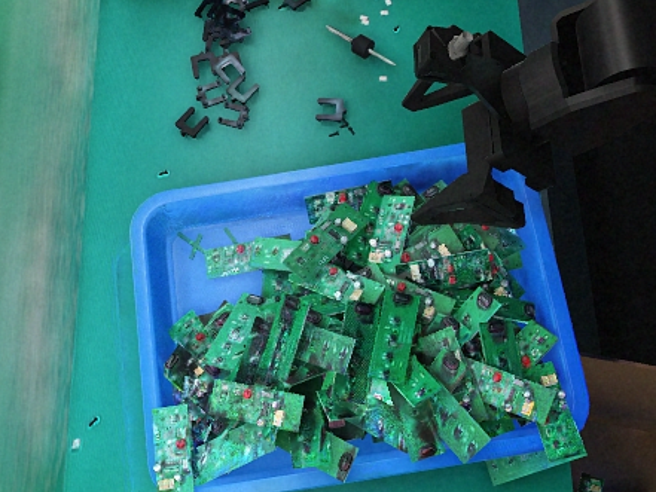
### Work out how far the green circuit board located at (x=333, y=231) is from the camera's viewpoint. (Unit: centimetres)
74.7 centimetres.

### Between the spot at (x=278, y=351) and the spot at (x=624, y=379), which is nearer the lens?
the spot at (x=278, y=351)

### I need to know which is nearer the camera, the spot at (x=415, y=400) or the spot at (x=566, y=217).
The spot at (x=415, y=400) is nearer.

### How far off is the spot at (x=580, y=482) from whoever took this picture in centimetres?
The spot at (x=580, y=482) sits about 108.0 centimetres away.

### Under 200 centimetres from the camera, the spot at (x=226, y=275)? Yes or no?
yes

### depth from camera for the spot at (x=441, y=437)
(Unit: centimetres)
The spot at (x=441, y=437) sits about 67.0 centimetres away.

